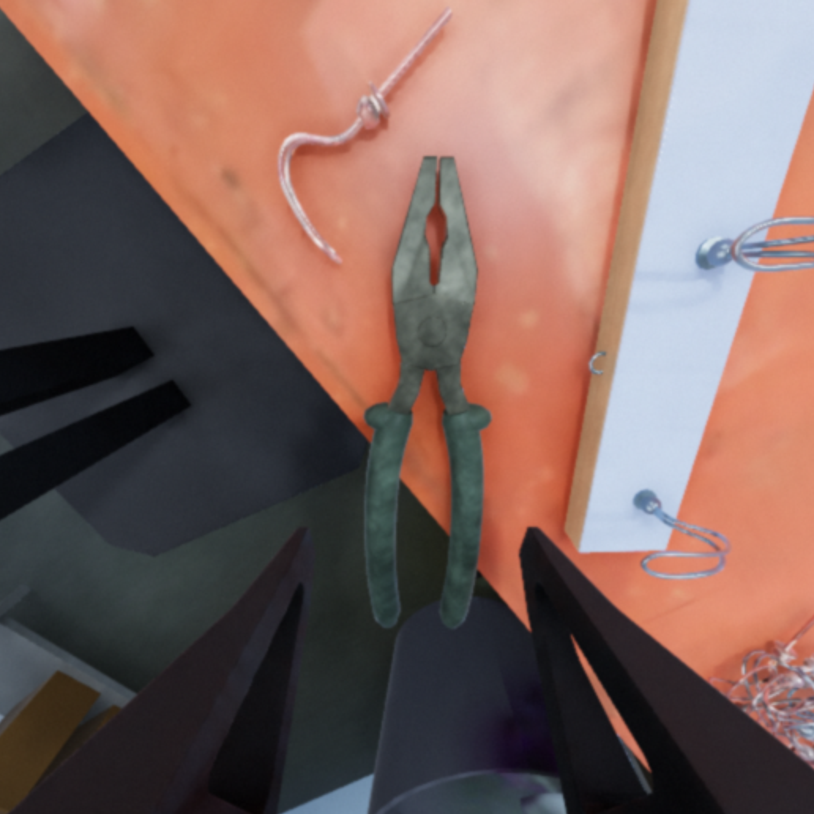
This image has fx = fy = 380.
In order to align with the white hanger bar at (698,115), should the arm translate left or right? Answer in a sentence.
That's right.
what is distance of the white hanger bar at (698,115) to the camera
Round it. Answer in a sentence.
It's roughly 0.09 meters from the lens.
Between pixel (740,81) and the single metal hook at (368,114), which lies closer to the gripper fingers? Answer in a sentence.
It's the single metal hook at (368,114).
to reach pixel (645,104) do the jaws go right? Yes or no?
yes
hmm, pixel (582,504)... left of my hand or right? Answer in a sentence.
Pretty sure it's right.
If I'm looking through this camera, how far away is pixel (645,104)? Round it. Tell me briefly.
Close to 0.10 meters.
